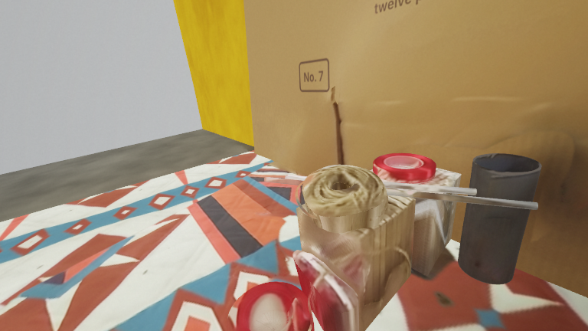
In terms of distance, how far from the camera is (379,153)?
0.457 meters

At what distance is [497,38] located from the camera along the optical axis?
0.909 ft

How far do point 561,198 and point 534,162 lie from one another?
4.9cm

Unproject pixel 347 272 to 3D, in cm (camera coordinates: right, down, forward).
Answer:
(5.1, 10.3, 24.7)

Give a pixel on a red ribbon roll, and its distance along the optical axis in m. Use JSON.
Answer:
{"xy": [428, 172], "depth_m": 0.314}

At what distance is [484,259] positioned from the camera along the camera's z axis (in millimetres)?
285

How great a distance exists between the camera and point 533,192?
24.9 centimetres

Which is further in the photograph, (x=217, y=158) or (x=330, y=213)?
(x=217, y=158)

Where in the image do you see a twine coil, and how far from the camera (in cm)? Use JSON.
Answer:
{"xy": [344, 195], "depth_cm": 23.5}

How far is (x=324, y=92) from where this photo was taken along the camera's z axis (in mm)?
538

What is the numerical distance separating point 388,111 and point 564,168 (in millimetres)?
221

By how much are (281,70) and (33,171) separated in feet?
4.049

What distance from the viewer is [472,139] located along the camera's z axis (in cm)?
32.0

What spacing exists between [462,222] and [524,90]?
0.584 ft

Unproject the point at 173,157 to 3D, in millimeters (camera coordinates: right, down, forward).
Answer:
(-484, -32, 1024)

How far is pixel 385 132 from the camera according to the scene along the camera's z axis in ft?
1.429

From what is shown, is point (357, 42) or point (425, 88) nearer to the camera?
point (425, 88)

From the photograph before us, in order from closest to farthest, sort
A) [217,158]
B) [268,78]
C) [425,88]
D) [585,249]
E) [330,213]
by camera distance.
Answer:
1. [330,213]
2. [585,249]
3. [425,88]
4. [268,78]
5. [217,158]

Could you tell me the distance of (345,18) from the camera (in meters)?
0.449

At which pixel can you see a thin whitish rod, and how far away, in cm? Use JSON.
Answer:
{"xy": [472, 198], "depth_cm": 25.7}
